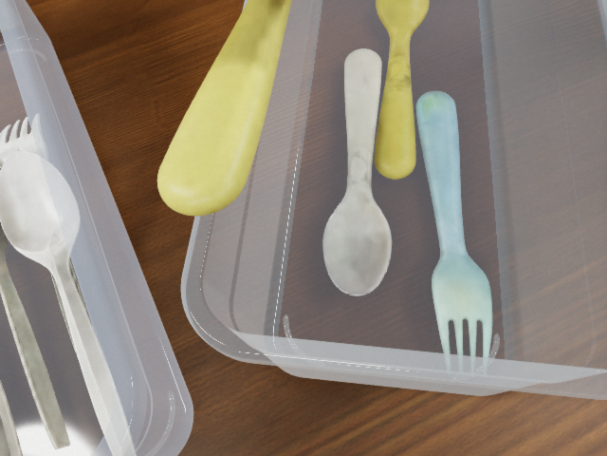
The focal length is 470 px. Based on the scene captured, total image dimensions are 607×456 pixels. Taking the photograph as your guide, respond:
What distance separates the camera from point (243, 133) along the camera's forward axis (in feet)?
0.385

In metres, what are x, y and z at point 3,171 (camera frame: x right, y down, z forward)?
(-0.153, -0.029, 0.240)

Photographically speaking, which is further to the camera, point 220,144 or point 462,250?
point 462,250

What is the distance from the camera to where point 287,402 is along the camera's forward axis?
21.1 centimetres

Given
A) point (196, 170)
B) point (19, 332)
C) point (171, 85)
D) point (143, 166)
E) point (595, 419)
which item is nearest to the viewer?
point (196, 170)

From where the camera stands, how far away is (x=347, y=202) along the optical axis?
238 mm

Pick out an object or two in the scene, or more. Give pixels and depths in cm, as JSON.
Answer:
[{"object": "light blue fork", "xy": [462, 278], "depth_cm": 21.5}, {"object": "yellow spoon", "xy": [398, 122], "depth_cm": 26.1}, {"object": "white spoon", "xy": [349, 233], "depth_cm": 23.8}]

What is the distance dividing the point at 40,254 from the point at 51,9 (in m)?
0.208

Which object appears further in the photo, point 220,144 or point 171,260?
point 171,260

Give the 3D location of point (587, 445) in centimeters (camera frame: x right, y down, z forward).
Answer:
(11.8, 9.0, 19.6)

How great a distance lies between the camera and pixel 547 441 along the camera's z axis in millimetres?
197

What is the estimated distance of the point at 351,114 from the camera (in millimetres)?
262

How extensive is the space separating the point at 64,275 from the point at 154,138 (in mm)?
97

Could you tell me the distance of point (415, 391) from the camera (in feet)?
0.686

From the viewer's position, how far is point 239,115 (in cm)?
12.0

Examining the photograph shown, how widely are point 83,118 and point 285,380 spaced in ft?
0.663

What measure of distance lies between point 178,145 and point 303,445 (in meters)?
0.146

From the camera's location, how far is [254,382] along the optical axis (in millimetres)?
215
